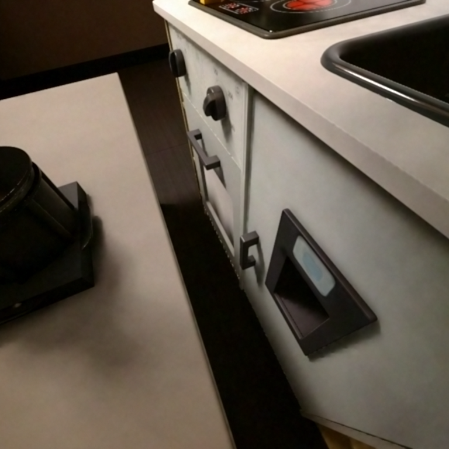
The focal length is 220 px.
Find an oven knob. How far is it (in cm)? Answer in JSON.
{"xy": [211, 103], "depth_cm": 26.3}
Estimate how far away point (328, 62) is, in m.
0.15
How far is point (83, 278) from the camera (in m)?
0.18
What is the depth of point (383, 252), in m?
0.12
